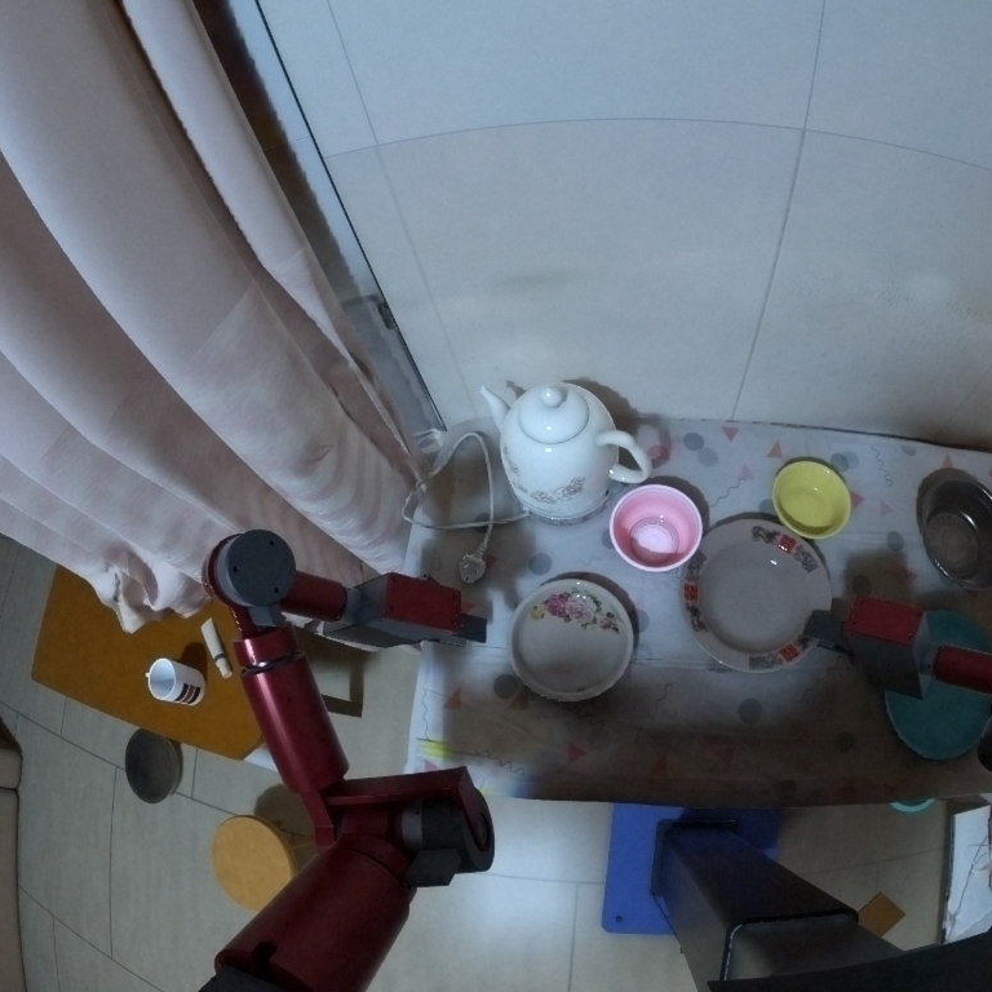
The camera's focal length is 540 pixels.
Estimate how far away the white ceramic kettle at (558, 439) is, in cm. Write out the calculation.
Actual size ≈ 14.6 cm
Edge pixels: (502, 458), (613, 422)
Apparent size = √((613 - 502)² + (458 - 422)²) = 117 px
Distance = focal length × actual size / apparent size = 540 × 14.6 / 117 = 67.4 cm
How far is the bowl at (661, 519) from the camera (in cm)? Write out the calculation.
Actual size ≈ 11.8 cm
Edge pixels: (609, 527), (702, 527)
Apparent size = 702 - 609 = 93 px
Distance = focal length × actual size / apparent size = 540 × 11.8 / 93 = 68.5 cm
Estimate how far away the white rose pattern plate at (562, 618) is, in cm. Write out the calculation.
Actual size ≈ 15.5 cm
Edge pixels: (506, 640), (632, 640)
Apparent size = 632 - 506 = 126 px
Distance = focal length × actual size / apparent size = 540 × 15.5 / 126 = 66.4 cm
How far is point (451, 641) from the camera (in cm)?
60.3
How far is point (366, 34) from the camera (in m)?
0.32
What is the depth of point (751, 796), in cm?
55.3
